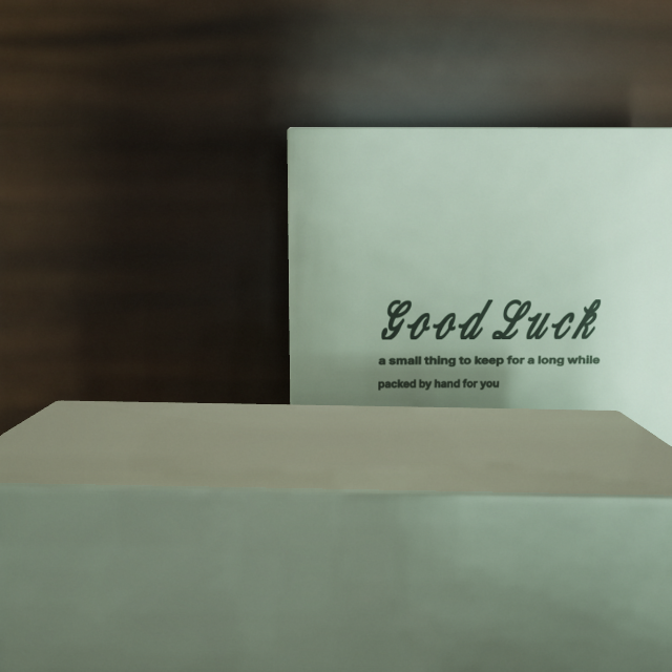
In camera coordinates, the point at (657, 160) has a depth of 5.7 inches.
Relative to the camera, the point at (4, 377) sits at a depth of 7.3 inches.
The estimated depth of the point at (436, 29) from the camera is 6.8 inches.
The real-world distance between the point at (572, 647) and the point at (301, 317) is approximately 3.4 inches.
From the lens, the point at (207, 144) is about 7.0 inches away.
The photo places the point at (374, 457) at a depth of 3.3 inches.
